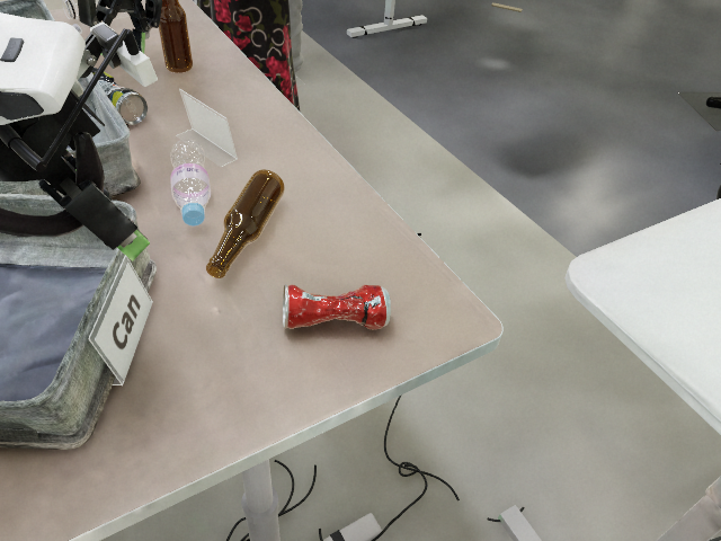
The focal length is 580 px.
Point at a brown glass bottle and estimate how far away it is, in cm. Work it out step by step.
Pixel: (269, 189)
Edges: (226, 213), (260, 235)
Apparent span = sqrt((260 - 226)^2 + (235 - 213)^2) = 40 px
True span ≈ 5.2 cm
Distance from the camera = focal length * true span / apparent span = 580 * 5.2 / 40 = 75.4 cm
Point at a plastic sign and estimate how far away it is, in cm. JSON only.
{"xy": [204, 127], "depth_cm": 95.5}
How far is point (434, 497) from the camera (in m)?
1.451
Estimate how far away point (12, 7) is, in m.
1.125
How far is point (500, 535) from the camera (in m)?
1.394
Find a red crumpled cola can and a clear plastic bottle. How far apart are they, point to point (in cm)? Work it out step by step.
Red crumpled cola can: pixel (374, 301), depth ≈ 67.3 cm
Clear plastic bottle: pixel (188, 174), depth ≈ 81.7 cm
Gap in the image plane ≈ 30.9 cm
Depth gap = 81.7 - 67.3 = 14.4 cm
Total distance = sqrt(gap in the image plane^2 + depth gap^2) = sqrt(30.9^2 + 14.4^2) = 34.1 cm
